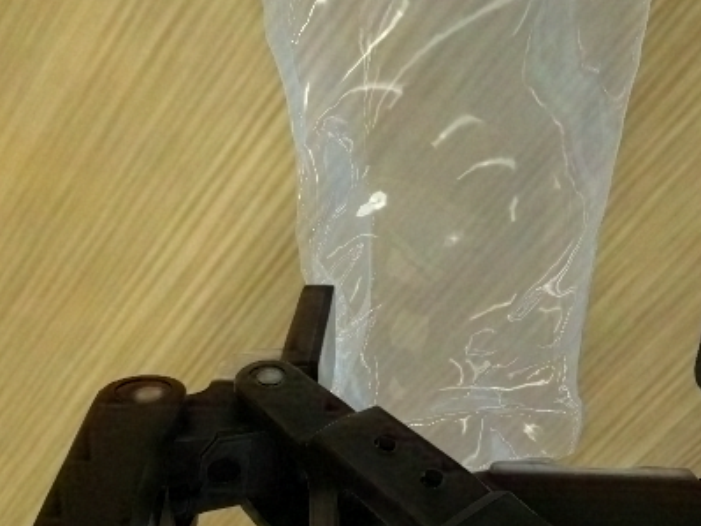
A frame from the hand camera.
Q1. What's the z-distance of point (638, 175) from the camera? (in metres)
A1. 0.211 metres.

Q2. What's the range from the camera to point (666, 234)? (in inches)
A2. 8.6 inches.

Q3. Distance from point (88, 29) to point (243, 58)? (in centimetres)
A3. 4.4 centimetres.

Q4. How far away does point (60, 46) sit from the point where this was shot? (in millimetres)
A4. 203 millimetres.

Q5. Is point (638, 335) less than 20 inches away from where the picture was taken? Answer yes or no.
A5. Yes.

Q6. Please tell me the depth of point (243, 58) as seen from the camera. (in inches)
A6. 7.9 inches.

